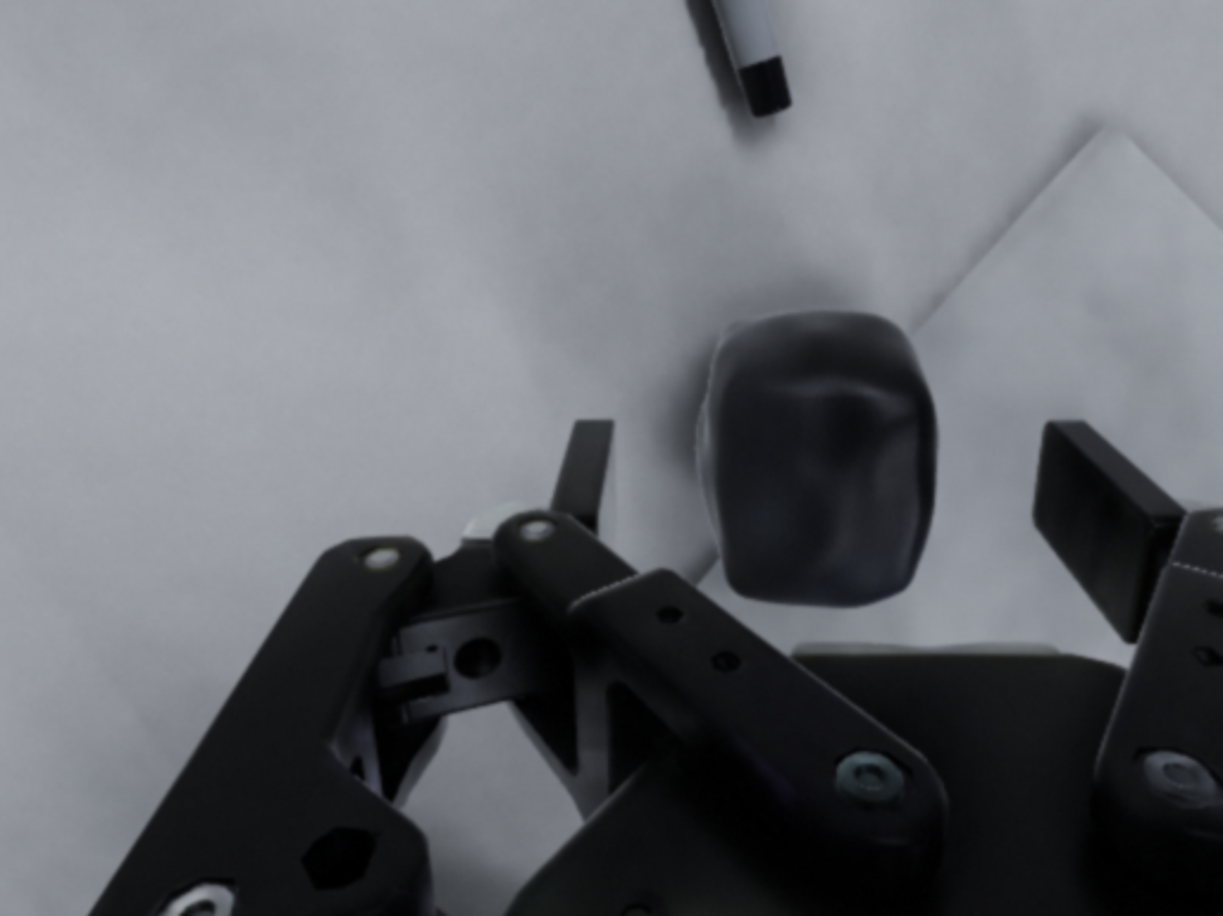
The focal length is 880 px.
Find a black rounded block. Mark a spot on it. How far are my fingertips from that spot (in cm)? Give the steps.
Where the fingertips would meet: at (819, 448), depth ≈ 17.1 cm
Black rounded block: at (830, 504), depth ≈ 15.7 cm
Forward = object depth - fingertip depth = 15.7 - 17.1 = -1.4 cm
Right of the fingertips ≈ 0.0 cm
Down from the fingertips ≈ 0.9 cm
Straight-line distance = √(forward² + right² + down²) = √((-1.4)² + 0.0² + 0.9²) = 1.7 cm
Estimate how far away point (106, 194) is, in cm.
18.8
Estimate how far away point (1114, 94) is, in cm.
19.0
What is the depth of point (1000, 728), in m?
0.09
